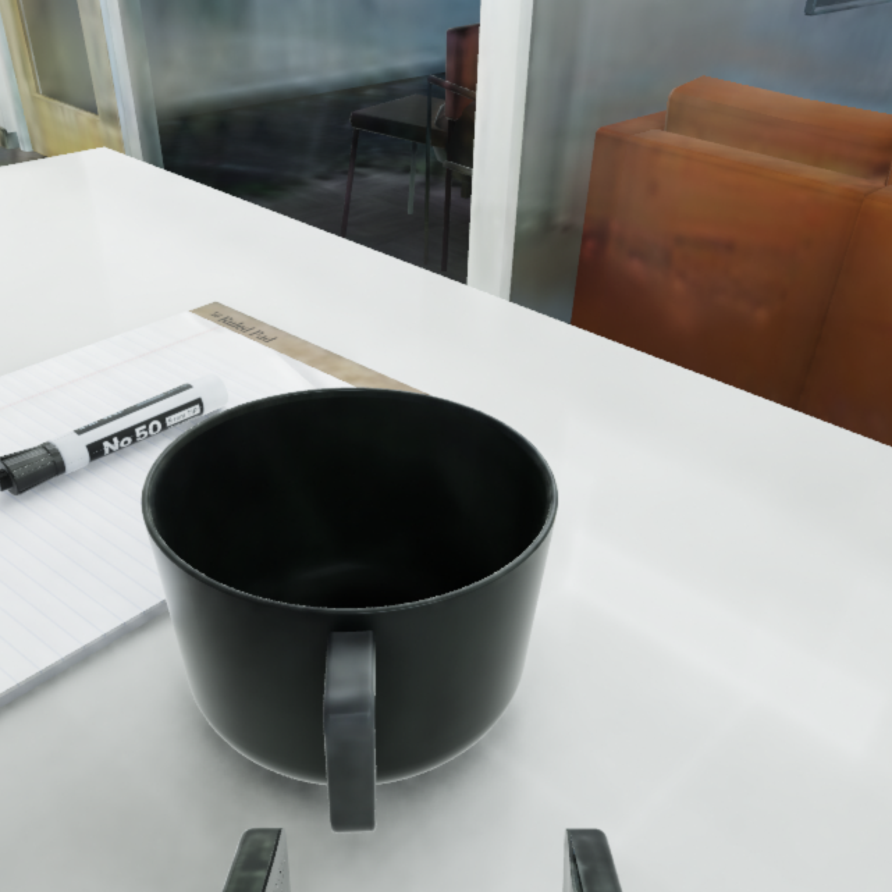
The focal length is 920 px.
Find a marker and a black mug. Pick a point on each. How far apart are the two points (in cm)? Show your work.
Marker: at (149, 425), depth ≈ 44.1 cm
Black mug: at (338, 575), depth ≈ 37.3 cm
Offset across the image ≈ 12.3 cm
Depth offset = 44.1 − 37.3 = 6.8 cm
Distance = √(offset across the image² + depth offset²) = √(12.3² + 6.8²) = 14.1 cm
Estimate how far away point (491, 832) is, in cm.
29.1
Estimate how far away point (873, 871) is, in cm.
28.6
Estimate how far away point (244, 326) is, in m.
0.556
